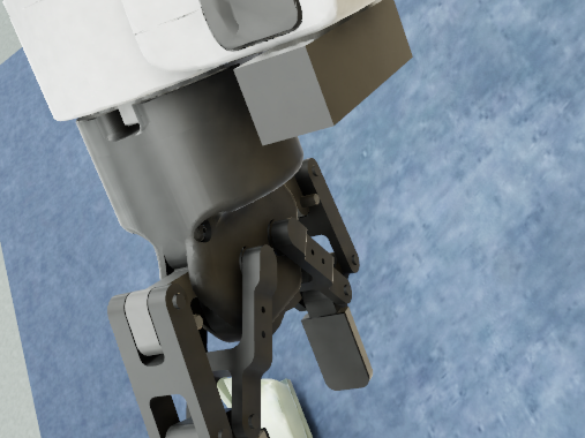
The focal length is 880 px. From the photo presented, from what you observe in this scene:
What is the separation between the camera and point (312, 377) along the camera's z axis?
762mm

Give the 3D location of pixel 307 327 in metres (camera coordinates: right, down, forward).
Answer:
(0.007, 0.049, 0.400)

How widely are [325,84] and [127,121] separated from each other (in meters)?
0.080

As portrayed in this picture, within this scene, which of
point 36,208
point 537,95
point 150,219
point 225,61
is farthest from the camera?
point 36,208

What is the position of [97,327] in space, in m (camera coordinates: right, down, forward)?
(-0.199, 0.111, 0.906)

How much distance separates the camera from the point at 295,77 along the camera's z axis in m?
0.257

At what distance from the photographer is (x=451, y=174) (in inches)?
30.04

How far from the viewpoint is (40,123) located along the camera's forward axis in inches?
42.15

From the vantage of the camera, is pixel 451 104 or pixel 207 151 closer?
pixel 207 151

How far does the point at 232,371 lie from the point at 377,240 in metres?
0.476

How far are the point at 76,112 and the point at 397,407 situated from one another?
484 millimetres

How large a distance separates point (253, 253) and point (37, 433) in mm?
1714

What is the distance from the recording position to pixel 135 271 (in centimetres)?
90.7

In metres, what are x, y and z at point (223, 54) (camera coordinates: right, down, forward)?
(-0.022, -0.052, 0.276)

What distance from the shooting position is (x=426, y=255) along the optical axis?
0.748 m

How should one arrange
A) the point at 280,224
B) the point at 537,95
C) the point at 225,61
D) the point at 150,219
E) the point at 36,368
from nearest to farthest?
the point at 225,61
the point at 150,219
the point at 280,224
the point at 537,95
the point at 36,368

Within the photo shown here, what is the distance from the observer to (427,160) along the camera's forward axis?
78.0 centimetres

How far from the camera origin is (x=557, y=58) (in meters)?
0.751

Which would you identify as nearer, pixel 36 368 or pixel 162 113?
pixel 162 113

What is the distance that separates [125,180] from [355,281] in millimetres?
485

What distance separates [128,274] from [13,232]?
19.6 centimetres

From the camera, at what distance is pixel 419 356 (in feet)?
2.359

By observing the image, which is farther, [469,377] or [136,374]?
[469,377]
